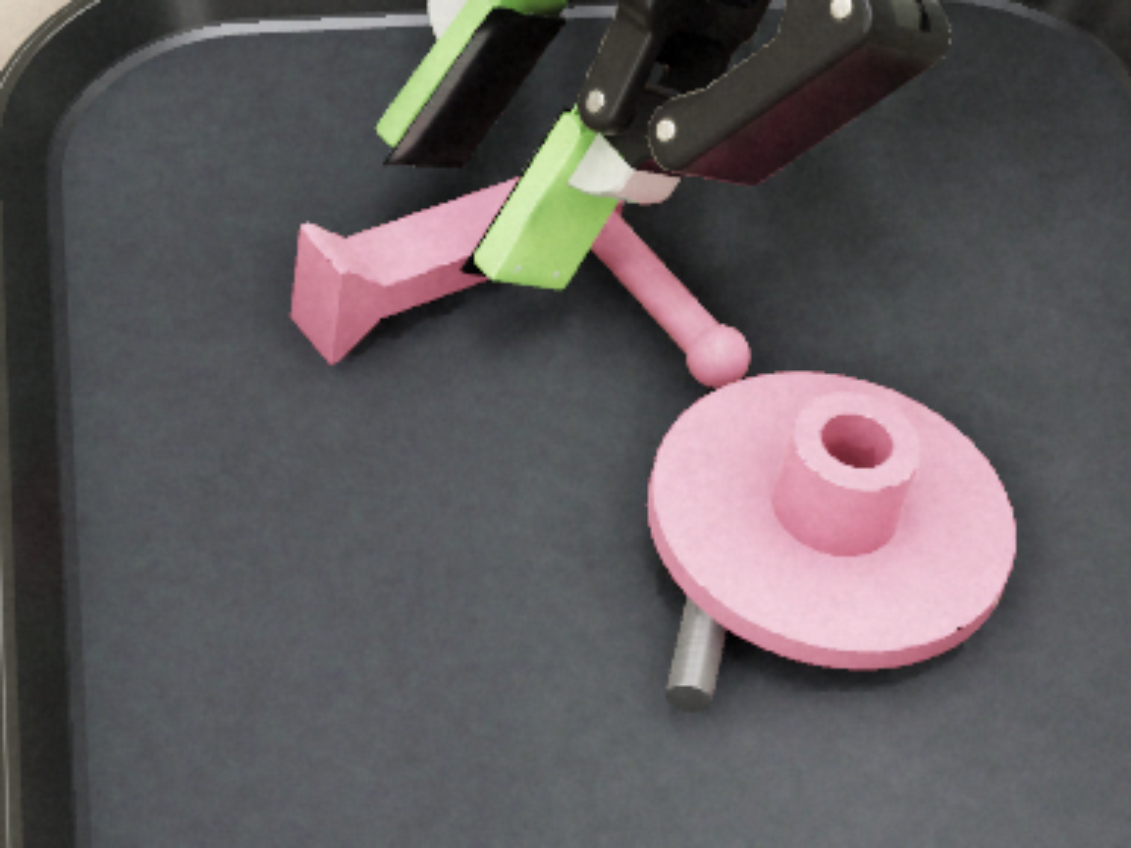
The pink disc is roughly 3in across.
The distance of the pin near <699, 625> from the pink disc near <755, 522> is about 1in.
Looking through the camera, the pink disc is about 37in away.
The camera is separated from the pin by 37in.
